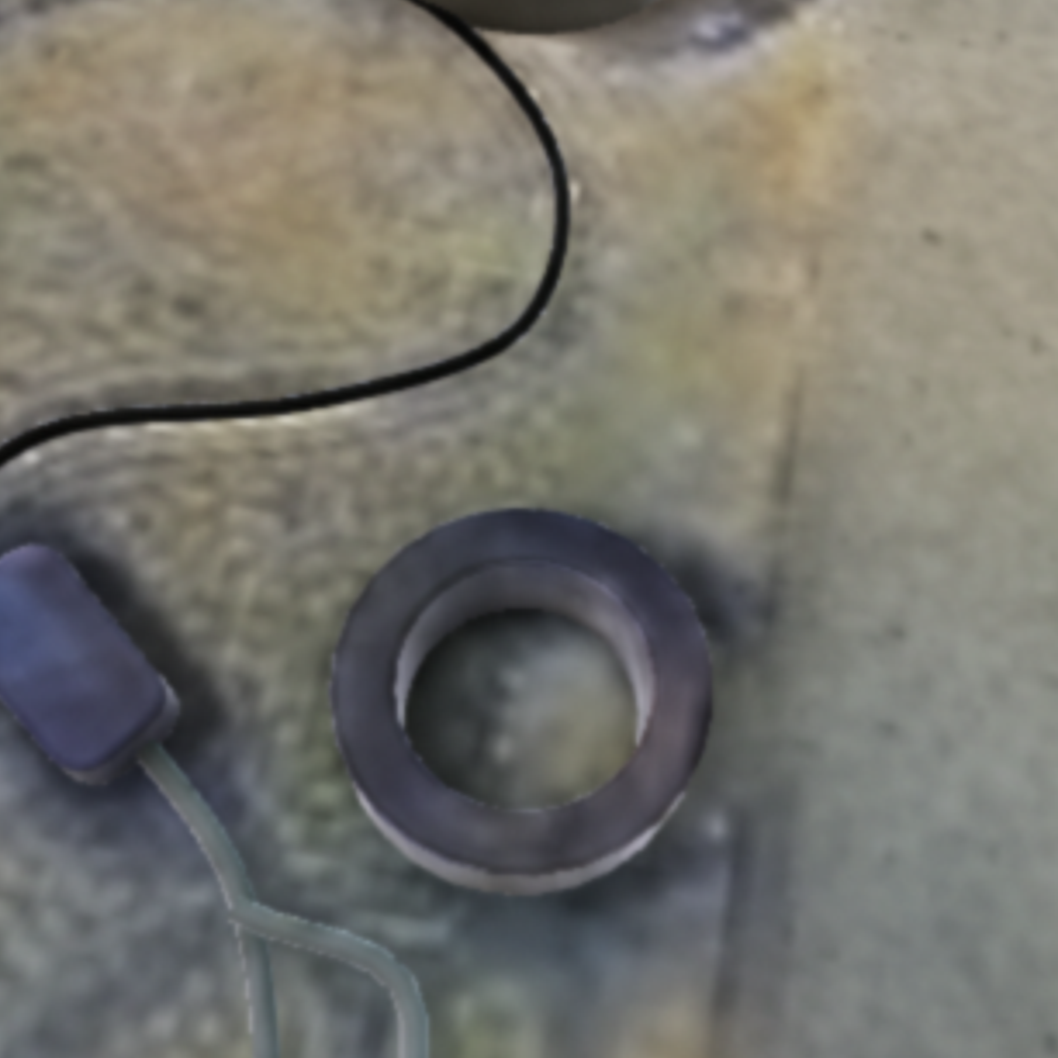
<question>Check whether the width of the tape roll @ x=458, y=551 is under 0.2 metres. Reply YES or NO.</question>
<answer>YES</answer>
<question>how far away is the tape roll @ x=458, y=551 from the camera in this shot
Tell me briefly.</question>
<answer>0.440 metres or so.</answer>
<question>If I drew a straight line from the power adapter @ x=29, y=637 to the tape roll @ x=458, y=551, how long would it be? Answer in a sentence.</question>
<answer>It's about 0.137 metres.</answer>
